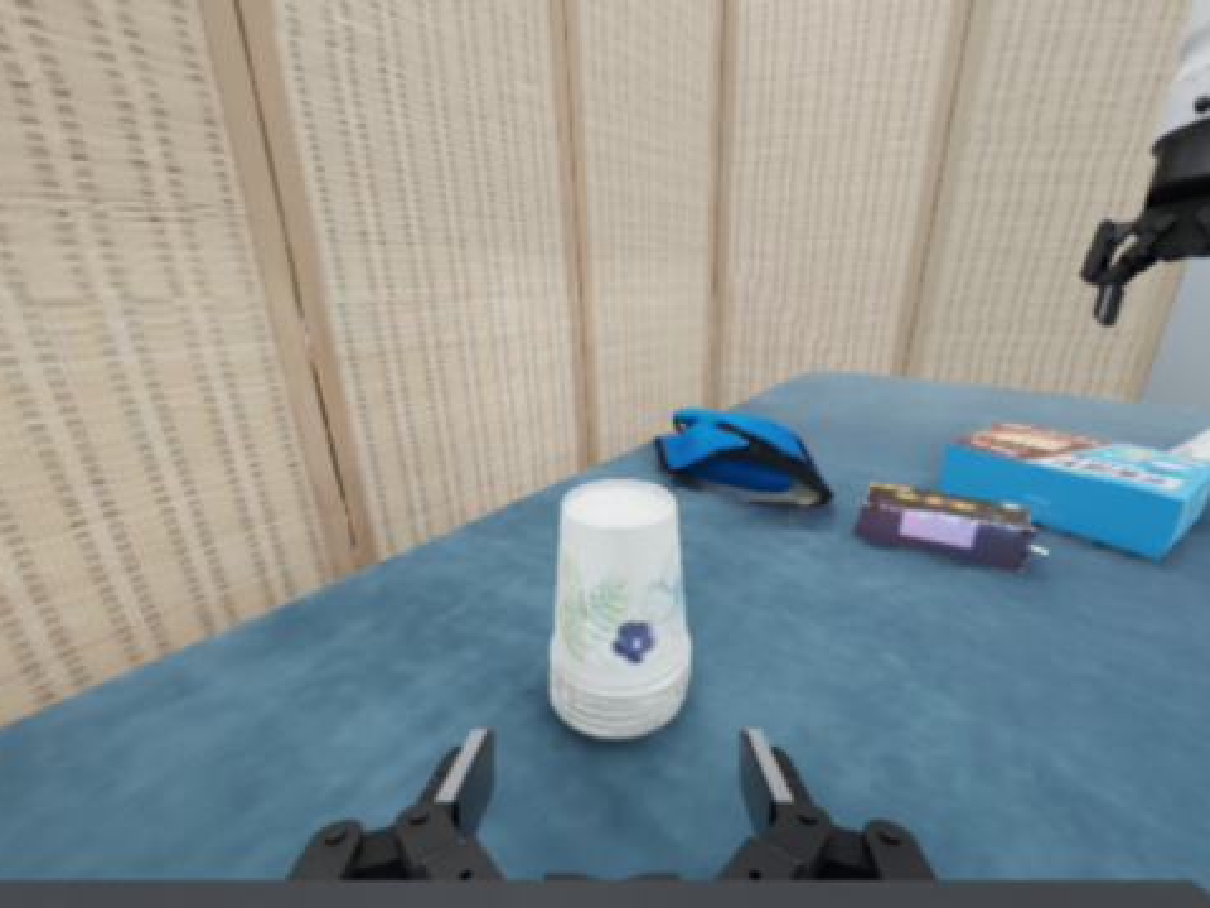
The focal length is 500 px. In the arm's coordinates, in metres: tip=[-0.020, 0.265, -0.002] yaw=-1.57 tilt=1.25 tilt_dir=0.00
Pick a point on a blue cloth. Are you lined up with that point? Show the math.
Blue cloth: pixel (767, 477)
Going straight down, the gripper lands at: (618, 827)
Gap right in the image: about 0.132 m
Gap up in the image: about 0.296 m
Image right, in the arm's axes = (cos(yaw), sin(yaw)) = (cos(-1.57), sin(-1.57)) = (0.001, -1.000)
Image up, in the arm's axes = (-sin(yaw), cos(yaw)) = (1.000, 0.001)
Move = gap right * image right + gap up * image up = 0.132 * (0.001, -1.000) + 0.296 * (1.000, 0.001) = (0.296, -0.132) m
New position = tip + move = (-0.020, 0.265) + (0.296, -0.132) = (0.276, 0.133) m
Distance to move = sqrt(0.296^2 + (-0.132)^2) = 0.324 m
Lined up (within 0.02 m)? 0.324 >= 0.02, so no
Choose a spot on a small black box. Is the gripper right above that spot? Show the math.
Small black box: pixel (979, 533)
Going straight down, the gripper lands at: (618, 827)
Gap right in the image: about 0.257 m
Gap up in the image: about 0.189 m
Image right, in the arm's axes = (cos(yaw), sin(yaw)) = (cos(-1.57), sin(-1.57)) = (0.001, -1.000)
Image up, in the arm's axes = (-sin(yaw), cos(yaw)) = (1.000, 0.001)
Move = gap right * image right + gap up * image up = 0.257 * (0.001, -1.000) + 0.189 * (1.000, 0.001) = (0.189, -0.257) m
New position = tip + move = (-0.020, 0.265) + (0.189, -0.257) = (0.169, 0.008) m
Distance to move = sqrt(0.189^2 + (-0.257)^2) = 0.319 m
Lined up (within 0.02 m)? 0.319 >= 0.02, so no
